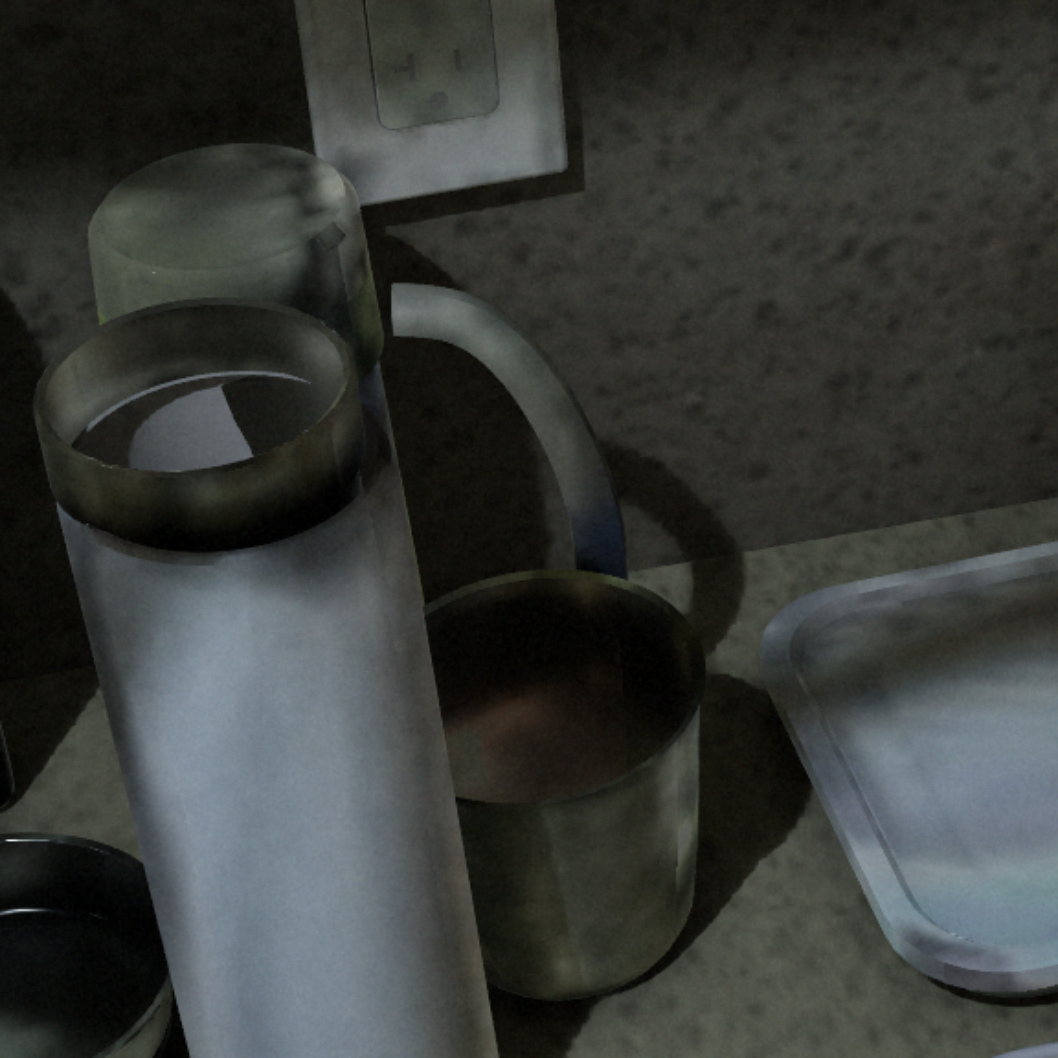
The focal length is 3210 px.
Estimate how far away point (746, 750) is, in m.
0.921
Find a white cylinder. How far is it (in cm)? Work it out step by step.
Location: (265, 529)
Edge pixels: (110, 730), (431, 657)
Span in the image = sqrt((431 - 110)^2 + (730 - 657)^2) = 329 px
True span: about 7.3 cm
Depth = focal length * true span / span in the image = 3210 * 7.3 / 329 = 71.2 cm
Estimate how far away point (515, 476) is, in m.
0.966
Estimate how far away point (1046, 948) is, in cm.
81.7
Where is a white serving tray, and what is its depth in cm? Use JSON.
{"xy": [990, 695], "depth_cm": 90.2}
